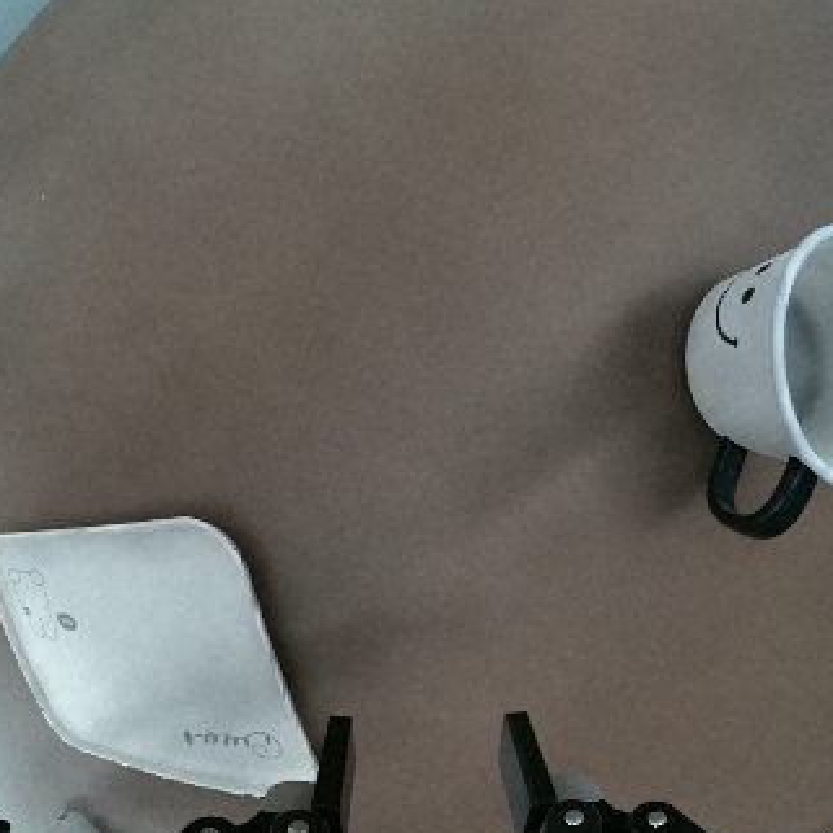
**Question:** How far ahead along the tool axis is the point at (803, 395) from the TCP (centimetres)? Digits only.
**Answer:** 7.4

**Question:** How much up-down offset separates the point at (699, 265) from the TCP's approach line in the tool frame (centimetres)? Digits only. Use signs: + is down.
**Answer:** -16.3

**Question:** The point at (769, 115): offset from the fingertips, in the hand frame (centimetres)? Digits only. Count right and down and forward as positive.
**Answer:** [20.9, -26.5, 8.2]

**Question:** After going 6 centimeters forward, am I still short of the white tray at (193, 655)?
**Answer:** yes

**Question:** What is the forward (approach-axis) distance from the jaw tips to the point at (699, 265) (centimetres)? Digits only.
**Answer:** 9.2

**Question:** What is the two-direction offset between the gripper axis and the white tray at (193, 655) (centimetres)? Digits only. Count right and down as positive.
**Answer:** [-14.4, 7.4]

